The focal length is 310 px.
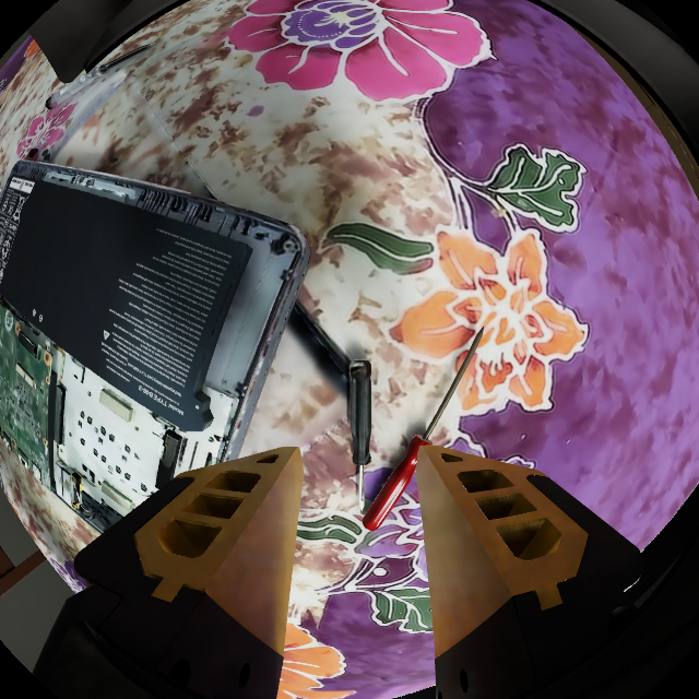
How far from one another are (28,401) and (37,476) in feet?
0.191

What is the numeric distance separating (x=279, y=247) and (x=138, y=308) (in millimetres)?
71

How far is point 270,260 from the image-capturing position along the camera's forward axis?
0.412ft

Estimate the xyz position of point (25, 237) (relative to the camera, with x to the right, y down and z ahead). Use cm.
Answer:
(-21.7, -7.5, 11.8)

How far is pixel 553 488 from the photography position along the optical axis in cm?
5.3

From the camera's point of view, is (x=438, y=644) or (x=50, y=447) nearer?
(x=438, y=644)

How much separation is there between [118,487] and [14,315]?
0.145 metres

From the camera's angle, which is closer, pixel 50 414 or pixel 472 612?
pixel 472 612

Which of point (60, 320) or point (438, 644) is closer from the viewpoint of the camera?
point (438, 644)

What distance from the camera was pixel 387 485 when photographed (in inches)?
5.69

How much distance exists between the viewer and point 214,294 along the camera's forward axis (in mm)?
118

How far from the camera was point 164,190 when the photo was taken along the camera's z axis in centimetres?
12.2

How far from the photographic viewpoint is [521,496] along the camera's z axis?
54mm

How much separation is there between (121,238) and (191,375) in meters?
0.078

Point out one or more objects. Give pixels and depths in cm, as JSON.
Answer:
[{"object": "red handled screwdriver", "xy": [372, 523], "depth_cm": 14.3}, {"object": "black handled screwdriver", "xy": [360, 382], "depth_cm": 13.9}]

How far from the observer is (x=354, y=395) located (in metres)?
0.140

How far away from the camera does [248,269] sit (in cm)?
12.6

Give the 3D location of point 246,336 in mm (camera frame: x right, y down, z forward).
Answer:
(-44, -5, 128)
